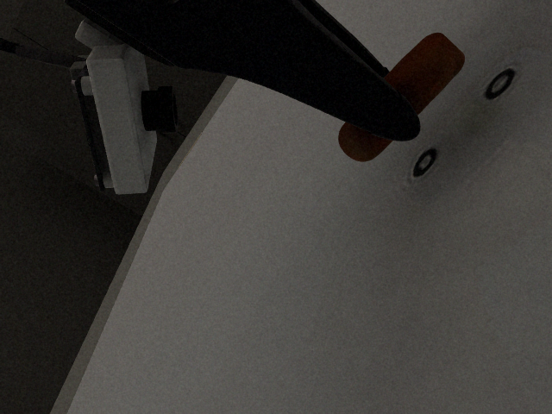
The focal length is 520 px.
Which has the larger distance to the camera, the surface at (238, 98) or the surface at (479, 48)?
The surface at (238, 98)
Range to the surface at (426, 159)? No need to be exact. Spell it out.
Eighteen centimetres
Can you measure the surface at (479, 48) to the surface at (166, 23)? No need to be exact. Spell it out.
Twelve centimetres
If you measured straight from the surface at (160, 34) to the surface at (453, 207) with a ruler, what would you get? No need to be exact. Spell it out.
Nine centimetres
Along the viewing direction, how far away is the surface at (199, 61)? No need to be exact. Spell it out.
Twelve centimetres
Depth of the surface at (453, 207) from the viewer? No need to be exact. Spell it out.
Fifteen centimetres
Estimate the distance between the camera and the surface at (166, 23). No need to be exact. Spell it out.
Eleven centimetres
